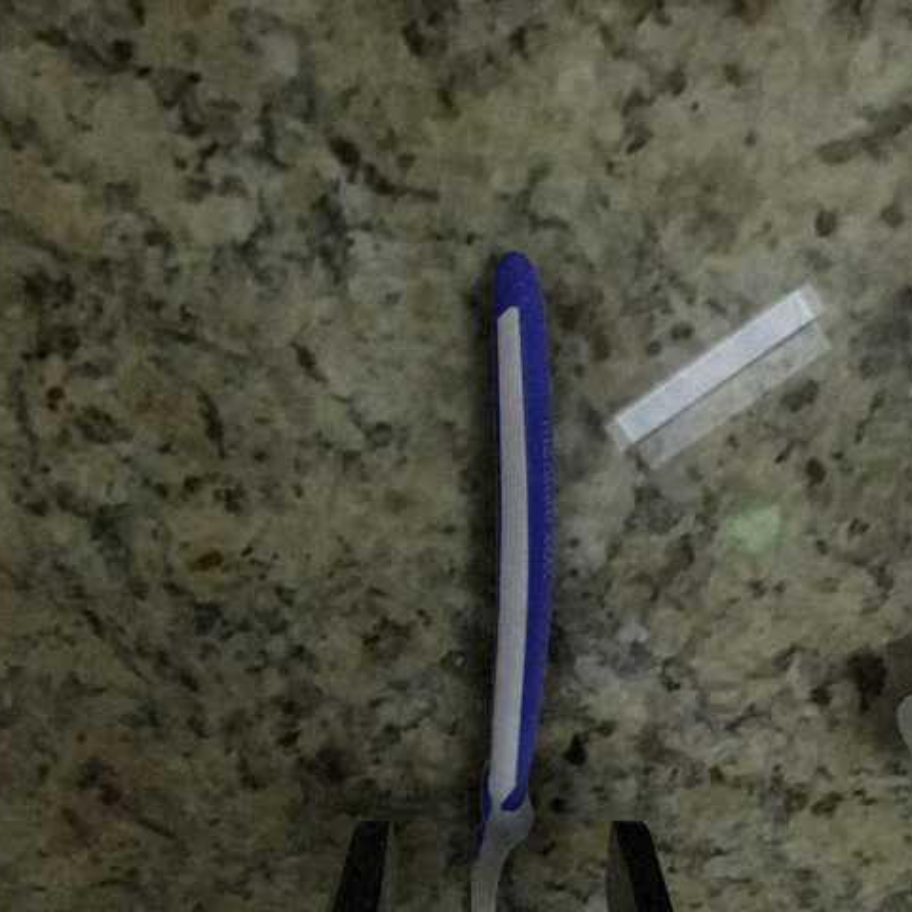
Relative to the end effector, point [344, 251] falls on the left.
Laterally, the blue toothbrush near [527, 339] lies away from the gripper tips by 0.4 centimetres right.
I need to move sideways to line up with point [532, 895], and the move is 0.8 centimetres right.
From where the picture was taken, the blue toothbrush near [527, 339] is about 8.1 centimetres away.
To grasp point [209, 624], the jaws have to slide left.
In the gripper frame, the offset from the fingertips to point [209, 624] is 6.4 centimetres left, 3.6 centimetres up and 2.0 centimetres forward.
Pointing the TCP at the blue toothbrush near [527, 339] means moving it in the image up.
